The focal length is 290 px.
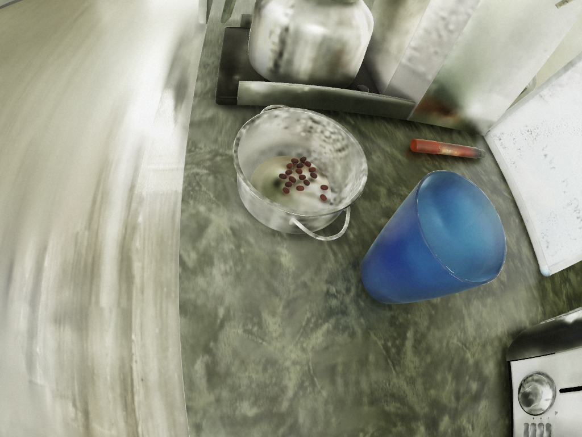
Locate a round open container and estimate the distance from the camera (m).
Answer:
[299, 211], 0.220 m

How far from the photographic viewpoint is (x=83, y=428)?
663 millimetres

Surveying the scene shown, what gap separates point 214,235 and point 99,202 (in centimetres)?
112.2

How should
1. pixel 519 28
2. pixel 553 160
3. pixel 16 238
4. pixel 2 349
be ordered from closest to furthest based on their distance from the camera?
pixel 519 28, pixel 553 160, pixel 2 349, pixel 16 238

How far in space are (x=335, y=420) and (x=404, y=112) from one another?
0.38 metres

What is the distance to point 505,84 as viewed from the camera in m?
0.31

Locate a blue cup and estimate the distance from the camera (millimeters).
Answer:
(458, 234), 219 millimeters

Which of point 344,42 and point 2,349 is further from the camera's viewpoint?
point 2,349

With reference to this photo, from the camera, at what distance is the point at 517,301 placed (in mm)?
290

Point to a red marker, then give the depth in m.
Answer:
(448, 149), 0.364 m

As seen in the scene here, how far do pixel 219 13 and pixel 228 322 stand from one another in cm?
54.9

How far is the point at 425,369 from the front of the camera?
0.23 m

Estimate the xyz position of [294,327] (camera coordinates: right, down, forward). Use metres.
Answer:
(0.003, 0.093, 0.236)

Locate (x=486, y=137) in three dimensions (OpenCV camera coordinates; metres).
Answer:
(0.350, -0.144, 0.423)

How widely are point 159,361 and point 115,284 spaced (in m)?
0.34

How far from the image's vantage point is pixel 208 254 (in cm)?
25.1

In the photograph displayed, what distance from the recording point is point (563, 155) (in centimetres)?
29.8

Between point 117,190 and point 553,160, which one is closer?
point 553,160

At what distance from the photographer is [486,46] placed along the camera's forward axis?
0.844 feet

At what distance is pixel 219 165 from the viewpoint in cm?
29.5
